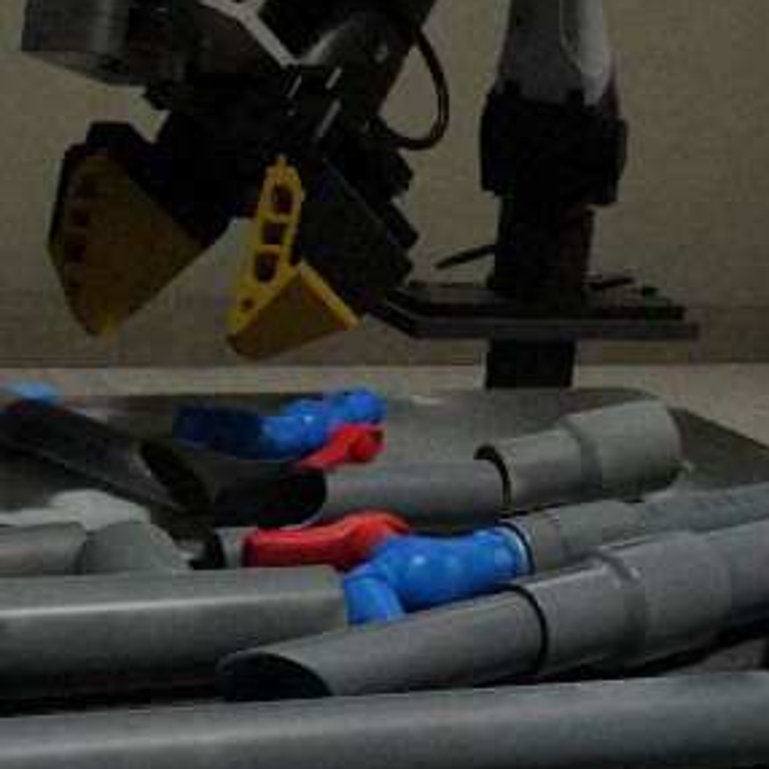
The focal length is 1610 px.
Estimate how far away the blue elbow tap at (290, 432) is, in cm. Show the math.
True size ~ 8.3 cm
Opposite edges: (182, 442), (378, 425)
Size in pixels = sqrt((378 - 182)**2 + (442 - 425)**2) = 197 px
Distance from the camera = focal length * true size / size in pixels = 1610 * 8.3 / 197 = 67.8 cm
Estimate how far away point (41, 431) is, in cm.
65.1
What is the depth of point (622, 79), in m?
2.288
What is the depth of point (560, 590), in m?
0.491
